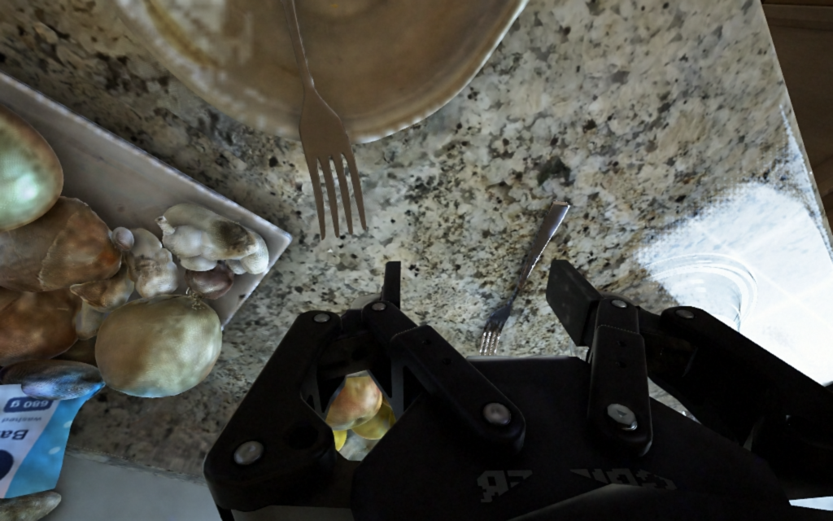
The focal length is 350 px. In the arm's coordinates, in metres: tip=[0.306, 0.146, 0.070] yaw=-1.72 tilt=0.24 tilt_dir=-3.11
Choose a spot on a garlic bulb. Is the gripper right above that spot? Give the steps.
Garlic bulb: at (207, 235)
Going straight down, the gripper lands at: (438, 159)
Offset right in the picture ≈ -0.177 m
Offset up in the picture ≈ -0.036 m
Picture right, in the arm's axes = (cos(yaw), sin(yaw)) = (cos(-1.72), sin(-1.72)) = (-0.149, -0.989)
Picture up, in the arm's axes = (-sin(yaw), cos(yaw)) = (0.989, -0.149)
Move = offset right × picture right + offset up × picture up = -0.177 × (-0.149, -0.989) + (-0.036) × (0.989, -0.149) = (-0.009, 0.180) m
Goal = tip + move = (0.306, 0.146) + (-0.009, 0.180) = (0.297, 0.326) m
Length of the move = √((-0.009)² + 0.180²) = 0.180 m
Lined up (within 0.02 m)? 0.180 ≥ 0.02, so no
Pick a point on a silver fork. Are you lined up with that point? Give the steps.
Silver fork: at (543, 230)
Going straight down, the gripper lands at: (438, 159)
Offset right in the picture ≈ 0.104 m
Offset up in the picture ≈ -0.072 m
Picture right, in the arm's axes = (cos(yaw), sin(yaw)) = (cos(-1.72), sin(-1.72)) = (-0.149, -0.989)
Picture up, in the arm's axes = (-sin(yaw), cos(yaw)) = (0.989, -0.149)
Move = offset right × picture right + offset up × picture up = 0.104 × (-0.149, -0.989) + (-0.072) × (0.989, -0.149) = (-0.087, -0.092) m
Goal = tip + move = (0.306, 0.146) + (-0.087, -0.092) = (0.219, 0.054) m
Length of the move = √((-0.087)² + (-0.092)²) = 0.127 m
Lined up (within 0.02 m)? 0.127 ≥ 0.02, so no
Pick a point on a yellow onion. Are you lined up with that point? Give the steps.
Yellow onion: at (189, 339)
Going straight down, the gripper lands at: (438, 159)
Offset right in the picture ≈ -0.210 m
Offset up in the picture ≈ -0.119 m
Picture right, in the arm's axes = (cos(yaw), sin(yaw)) = (cos(-1.72), sin(-1.72)) = (-0.149, -0.989)
Picture up, in the arm's axes = (-sin(yaw), cos(yaw)) = (0.989, -0.149)
Move = offset right × picture right + offset up × picture up = -0.210 × (-0.149, -0.989) + (-0.119) × (0.989, -0.149) = (-0.086, 0.225) m
Goal = tip + move = (0.306, 0.146) + (-0.086, 0.225) = (0.220, 0.371) m
Length of the move = √((-0.086)² + 0.225²) = 0.241 m
Lined up (within 0.02 m)? 0.241 ≥ 0.02, so no
